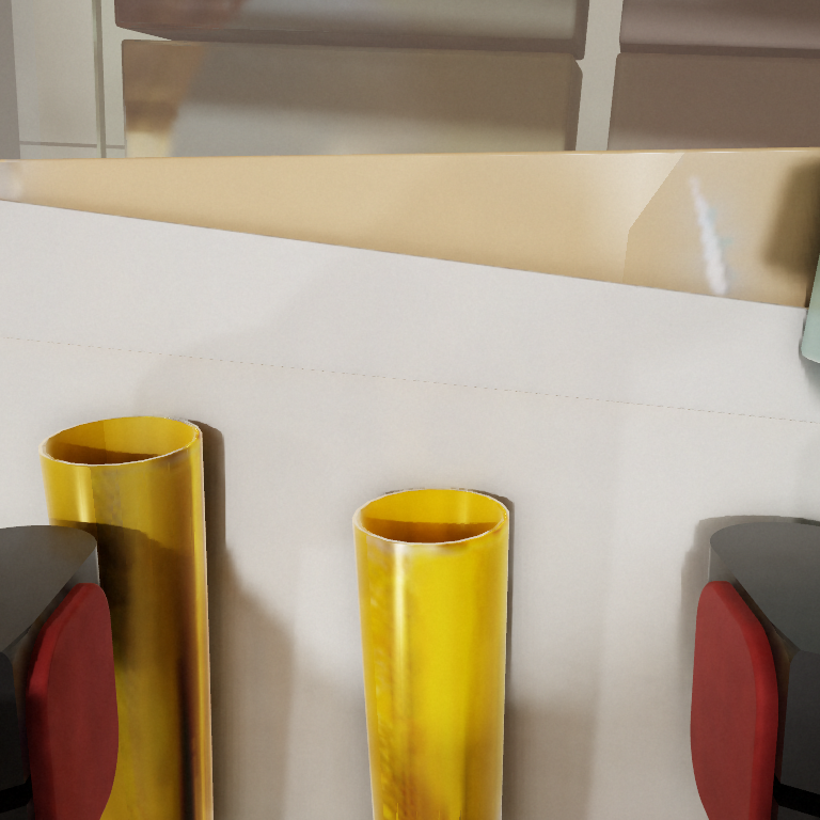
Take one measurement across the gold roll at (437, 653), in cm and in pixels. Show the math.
True size ≈ 2.4 cm
Opposite edges: (362, 653), (505, 653)
Size in the image = 505 - 362 = 143 px
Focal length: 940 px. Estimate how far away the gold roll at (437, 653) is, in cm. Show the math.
Distance from the camera = focal length * true size / size in the image = 940 * 2.4 / 143 = 15.8 cm
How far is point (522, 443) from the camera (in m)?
0.168
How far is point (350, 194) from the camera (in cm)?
16.7
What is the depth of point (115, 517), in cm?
15.9
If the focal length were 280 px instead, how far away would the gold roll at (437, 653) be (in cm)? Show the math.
Distance from the camera = focal length * true size / size in the image = 280 * 2.4 / 143 = 4.7 cm
